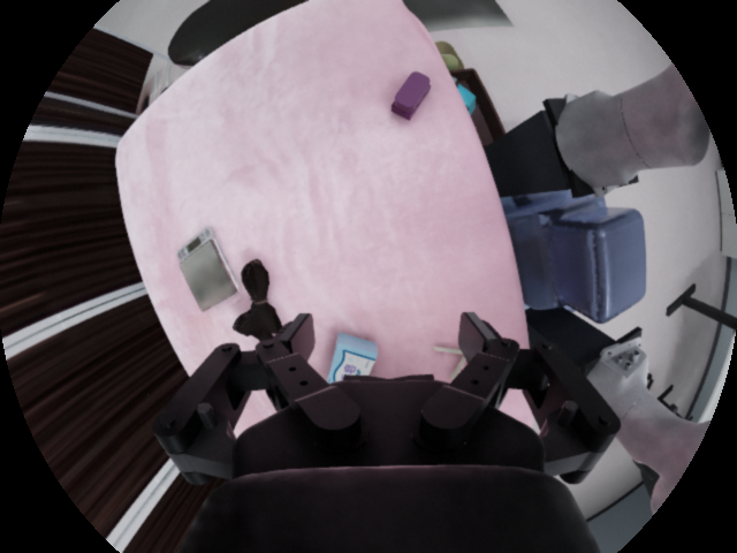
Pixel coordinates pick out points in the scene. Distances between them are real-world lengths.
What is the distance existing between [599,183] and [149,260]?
33.49 inches

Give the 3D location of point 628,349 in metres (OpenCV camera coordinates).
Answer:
(0.588, 0.166, 0.348)

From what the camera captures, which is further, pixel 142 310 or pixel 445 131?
pixel 142 310

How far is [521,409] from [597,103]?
0.56 m

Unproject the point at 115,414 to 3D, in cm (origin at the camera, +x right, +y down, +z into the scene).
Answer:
(-68.5, 37.3, 37.5)

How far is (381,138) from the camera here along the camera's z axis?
1.073ft

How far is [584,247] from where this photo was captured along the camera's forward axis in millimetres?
353

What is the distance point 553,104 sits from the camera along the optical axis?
0.27 metres

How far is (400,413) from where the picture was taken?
0.210 feet

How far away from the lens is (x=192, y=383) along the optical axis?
6.9cm

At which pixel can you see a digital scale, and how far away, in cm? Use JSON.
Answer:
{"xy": [207, 263], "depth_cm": 37.4}

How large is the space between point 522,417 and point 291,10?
0.93 m

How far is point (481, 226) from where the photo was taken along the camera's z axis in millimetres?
345

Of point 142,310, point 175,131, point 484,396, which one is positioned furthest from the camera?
point 142,310

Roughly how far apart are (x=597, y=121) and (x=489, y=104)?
2.172 ft

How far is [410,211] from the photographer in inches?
13.72

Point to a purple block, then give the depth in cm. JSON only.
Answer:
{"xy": [413, 92], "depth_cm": 27.3}

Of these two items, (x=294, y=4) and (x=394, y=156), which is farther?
(x=294, y=4)

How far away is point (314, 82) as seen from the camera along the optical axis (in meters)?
0.31
